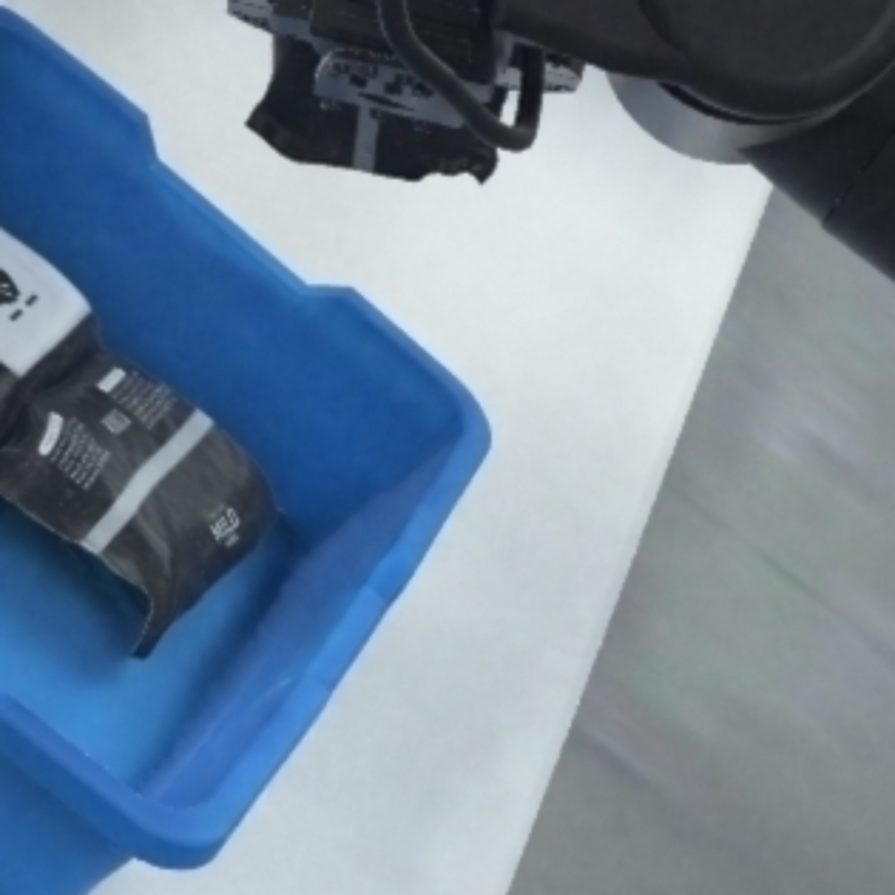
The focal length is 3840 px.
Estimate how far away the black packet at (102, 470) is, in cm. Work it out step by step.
True size: about 8.5 cm
Endpoints: (30, 397), (215, 583)
Apparent size = sqrt((215 - 30)^2 + (583 - 397)^2) = 262 px
Distance = focal length * true size / apparent size = 3840 * 8.5 / 262 = 124.6 cm
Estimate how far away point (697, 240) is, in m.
1.696
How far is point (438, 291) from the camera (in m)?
1.521
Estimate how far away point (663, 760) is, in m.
2.887
